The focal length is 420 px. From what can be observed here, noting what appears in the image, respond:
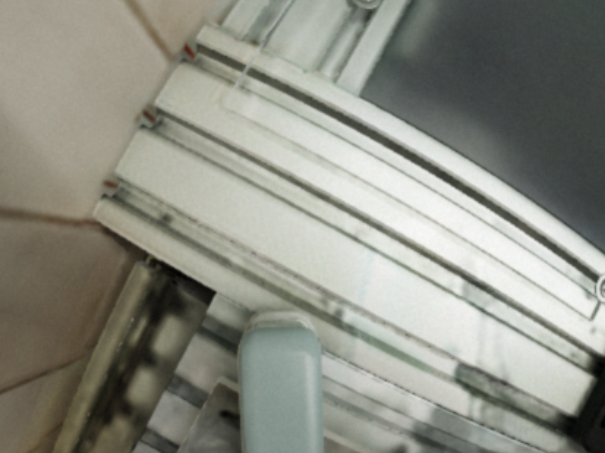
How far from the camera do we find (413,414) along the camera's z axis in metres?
0.163

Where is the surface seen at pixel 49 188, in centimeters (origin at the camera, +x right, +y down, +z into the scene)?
(-7.7, -1.2, 11.1)

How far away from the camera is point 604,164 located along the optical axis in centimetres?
15.1

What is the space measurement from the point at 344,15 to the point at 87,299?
0.165m

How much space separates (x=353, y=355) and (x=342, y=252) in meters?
0.038

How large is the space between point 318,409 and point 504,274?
8.9 cm

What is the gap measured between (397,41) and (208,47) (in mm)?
73

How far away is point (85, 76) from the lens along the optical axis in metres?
0.101

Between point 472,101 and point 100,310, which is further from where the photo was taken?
point 100,310

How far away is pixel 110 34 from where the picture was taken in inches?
3.98

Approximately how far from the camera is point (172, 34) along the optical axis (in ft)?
0.430

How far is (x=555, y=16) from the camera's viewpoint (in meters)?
0.153

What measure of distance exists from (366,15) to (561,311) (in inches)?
5.77

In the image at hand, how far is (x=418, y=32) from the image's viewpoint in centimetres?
14.9

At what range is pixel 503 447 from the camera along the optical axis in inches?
6.47

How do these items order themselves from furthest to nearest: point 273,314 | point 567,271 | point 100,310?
1. point 100,310
2. point 567,271
3. point 273,314

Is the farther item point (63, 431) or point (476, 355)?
point (63, 431)

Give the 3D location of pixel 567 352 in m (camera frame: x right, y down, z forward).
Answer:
(0.121, 0.056, 0.158)

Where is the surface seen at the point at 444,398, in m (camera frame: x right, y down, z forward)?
(0.055, 0.066, 0.147)

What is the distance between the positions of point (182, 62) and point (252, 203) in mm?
61

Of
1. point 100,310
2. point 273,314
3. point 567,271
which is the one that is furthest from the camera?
point 100,310

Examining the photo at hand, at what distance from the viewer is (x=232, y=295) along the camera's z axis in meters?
0.145
